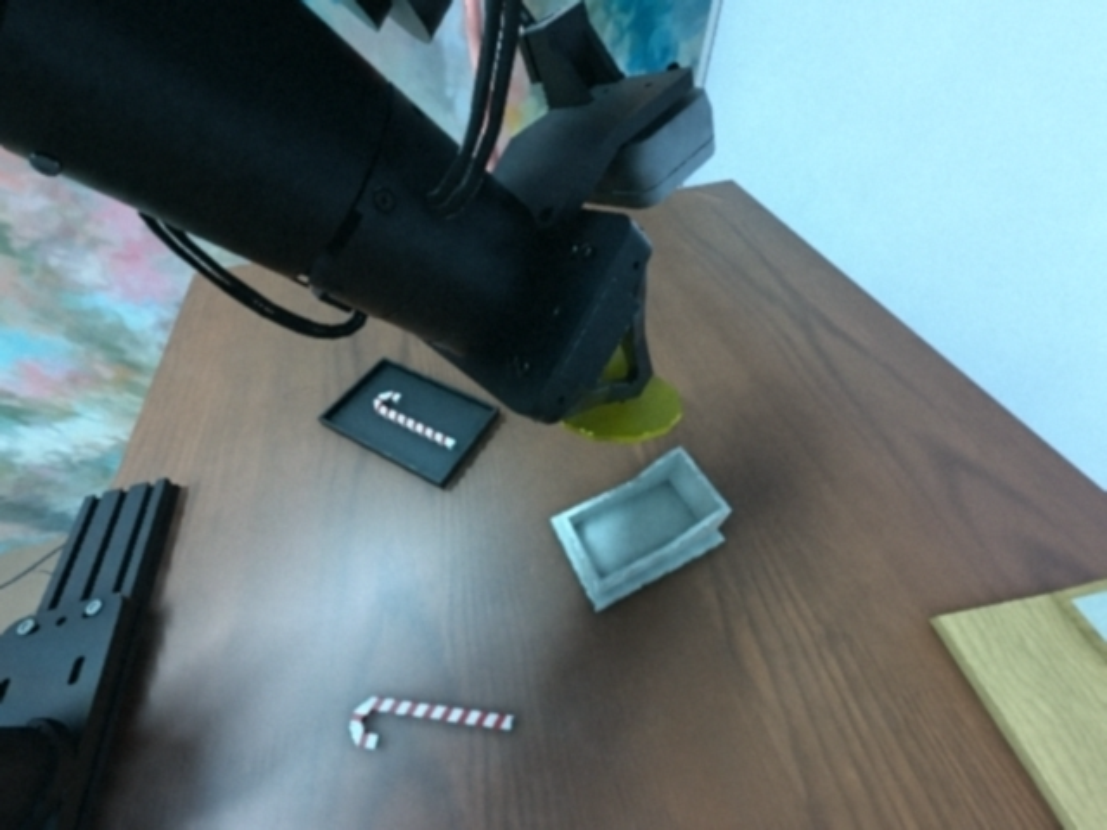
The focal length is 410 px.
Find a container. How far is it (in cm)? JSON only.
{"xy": [625, 526], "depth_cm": 31.8}
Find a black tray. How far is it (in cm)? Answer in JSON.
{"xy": [372, 427], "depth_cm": 38.6}
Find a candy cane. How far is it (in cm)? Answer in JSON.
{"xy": [377, 403], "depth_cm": 39.5}
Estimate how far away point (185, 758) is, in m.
0.249
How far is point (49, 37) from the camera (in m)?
0.060
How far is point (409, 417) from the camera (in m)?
0.392
